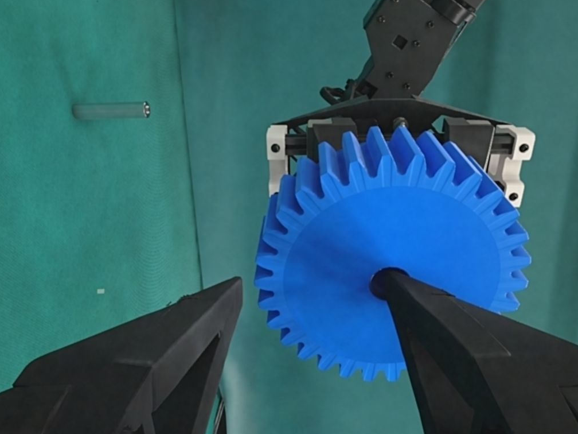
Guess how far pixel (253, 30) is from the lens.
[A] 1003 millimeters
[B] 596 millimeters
[B]
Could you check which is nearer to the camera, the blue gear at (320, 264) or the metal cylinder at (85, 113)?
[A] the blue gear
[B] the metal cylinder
[A]
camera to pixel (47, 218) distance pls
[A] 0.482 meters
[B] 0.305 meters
[B]
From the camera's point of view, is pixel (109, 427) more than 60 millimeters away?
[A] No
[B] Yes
[B]
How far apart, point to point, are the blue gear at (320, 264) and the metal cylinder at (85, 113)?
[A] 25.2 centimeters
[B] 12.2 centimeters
[A]
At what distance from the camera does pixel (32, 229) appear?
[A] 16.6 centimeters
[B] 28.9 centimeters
[B]
